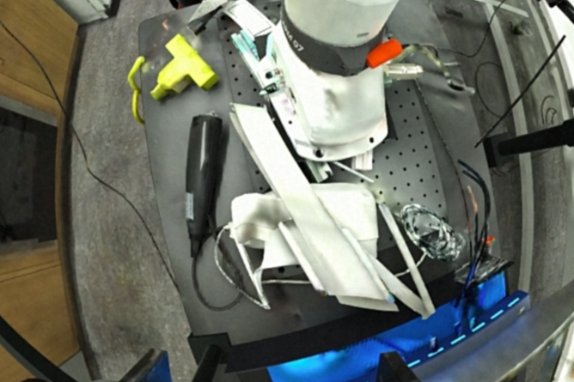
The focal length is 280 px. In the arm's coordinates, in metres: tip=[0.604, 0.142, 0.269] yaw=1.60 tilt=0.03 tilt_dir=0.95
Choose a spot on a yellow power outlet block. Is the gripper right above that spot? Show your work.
Yellow power outlet block: at (173, 73)
Spot straight below the gripper: (273, 257)
Error right in the picture: about -0.160 m
Error up in the picture: about 0.264 m
Picture right, in the arm's axes = (cos(yaw), sin(yaw)) = (cos(1.60), sin(1.60)) = (-0.029, 1.000)
Picture up, in the arm's axes = (-sin(yaw), cos(yaw)) = (-1.000, -0.029)
Move = error right * picture right + error up * picture up = -0.160 * (-0.029, 1.000) + 0.264 * (-1.000, -0.029) = (-0.259, -0.168) m
Goal = tip + move = (0.604, 0.142) + (-0.259, -0.168) = (0.345, -0.026) m
Length of the move = sqrt((-0.259)^2 + (-0.168)^2) = 0.309 m
Lined up (within 0.02 m)? 0.309 >= 0.02, so no
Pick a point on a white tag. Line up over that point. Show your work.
White tag: at (206, 7)
Spot straight below the gripper: (273, 257)
Error right in the picture: about -0.103 m
Error up in the picture: about 0.354 m
Picture right, in the arm's axes = (cos(yaw), sin(yaw)) = (cos(1.60), sin(1.60)) = (-0.029, 1.000)
Picture up, in the arm's axes = (-sin(yaw), cos(yaw)) = (-1.000, -0.029)
Move = error right * picture right + error up * picture up = -0.103 * (-0.029, 1.000) + 0.354 * (-1.000, -0.029) = (-0.351, -0.113) m
Goal = tip + move = (0.604, 0.142) + (-0.351, -0.113) = (0.253, 0.029) m
Length of the move = sqrt((-0.351)^2 + (-0.113)^2) = 0.369 m
Lined up already (within 0.02 m)? 0.369 >= 0.02, so no
